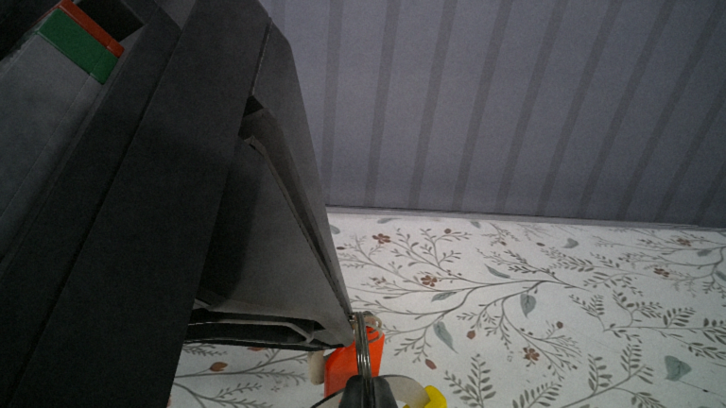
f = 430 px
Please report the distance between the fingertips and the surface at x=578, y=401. 0.277 m
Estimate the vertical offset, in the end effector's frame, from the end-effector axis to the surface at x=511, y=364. 0.179 m down
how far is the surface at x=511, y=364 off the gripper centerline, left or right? 0.116 m to the right
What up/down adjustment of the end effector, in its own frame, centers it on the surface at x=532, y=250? 0.179 m down
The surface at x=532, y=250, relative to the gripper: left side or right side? right
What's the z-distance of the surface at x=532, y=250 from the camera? 0.467 m
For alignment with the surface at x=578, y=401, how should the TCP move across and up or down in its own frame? 0.155 m to the right, then 0.185 m down
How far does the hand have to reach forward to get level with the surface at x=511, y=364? 0.166 m
